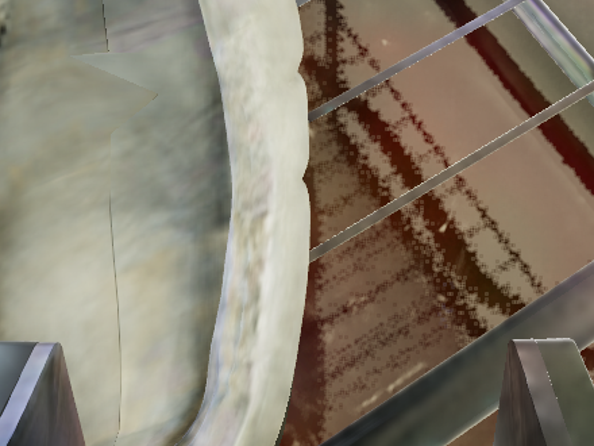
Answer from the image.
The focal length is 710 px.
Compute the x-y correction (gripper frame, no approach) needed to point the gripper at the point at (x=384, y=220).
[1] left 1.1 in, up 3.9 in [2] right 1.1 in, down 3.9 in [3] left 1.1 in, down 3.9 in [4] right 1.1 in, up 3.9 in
2

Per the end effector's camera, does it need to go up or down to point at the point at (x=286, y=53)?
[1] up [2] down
1

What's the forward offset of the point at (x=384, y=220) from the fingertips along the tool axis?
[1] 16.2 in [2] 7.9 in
2

